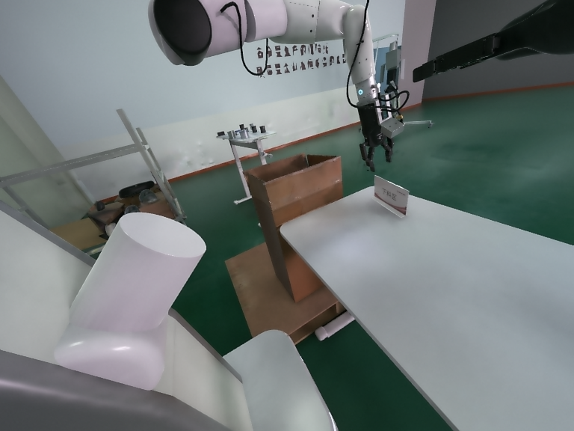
Measured from the camera, the farther of the point at column 95, row 387 and the large cardboard box at column 279, row 185 is the large cardboard box at column 279, row 185.
Of the point at column 234, row 21 and the point at column 517, row 426, the one farther from the camera is the point at column 234, row 21.
Seen from the camera, of the point at column 502, row 299 and the point at column 501, row 400 the further one is the point at column 502, row 299.
Looking through the camera, the point at column 517, row 316 is about fifteen inches away.
